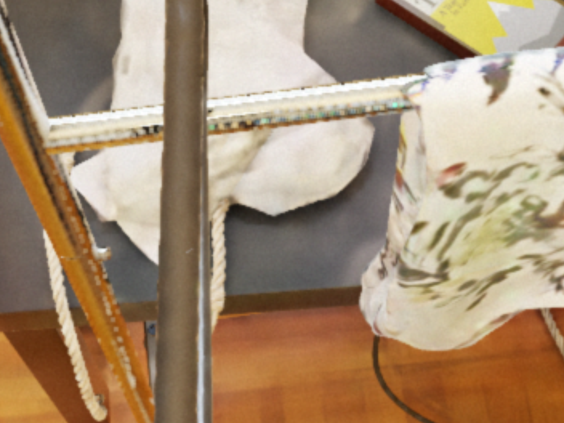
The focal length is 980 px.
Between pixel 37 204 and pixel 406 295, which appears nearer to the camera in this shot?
pixel 37 204

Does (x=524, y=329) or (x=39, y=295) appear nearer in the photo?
(x=39, y=295)

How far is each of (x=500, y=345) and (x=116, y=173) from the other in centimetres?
65.3

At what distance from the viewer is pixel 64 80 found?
3.132ft

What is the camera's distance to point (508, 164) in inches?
20.33

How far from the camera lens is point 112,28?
982mm

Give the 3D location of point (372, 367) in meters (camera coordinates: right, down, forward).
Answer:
(0.119, 0.207, 1.306)

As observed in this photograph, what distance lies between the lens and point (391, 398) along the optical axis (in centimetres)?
128.1

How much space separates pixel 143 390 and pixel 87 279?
26.7 cm

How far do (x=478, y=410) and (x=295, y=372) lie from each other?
0.240 meters

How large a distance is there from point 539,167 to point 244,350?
2.731ft

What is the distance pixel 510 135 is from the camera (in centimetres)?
48.4

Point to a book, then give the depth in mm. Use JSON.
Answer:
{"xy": [460, 7], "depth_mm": 973}

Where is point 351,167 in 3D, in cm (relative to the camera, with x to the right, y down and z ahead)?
(6.2, -3.9, 88.7)

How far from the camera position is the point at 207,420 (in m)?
0.273

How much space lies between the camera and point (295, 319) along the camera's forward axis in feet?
4.369

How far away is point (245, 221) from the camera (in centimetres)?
89.4

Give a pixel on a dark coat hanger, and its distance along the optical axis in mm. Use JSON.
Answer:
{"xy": [188, 226], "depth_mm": 159}

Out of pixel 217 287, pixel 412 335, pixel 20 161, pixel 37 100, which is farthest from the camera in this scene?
pixel 217 287
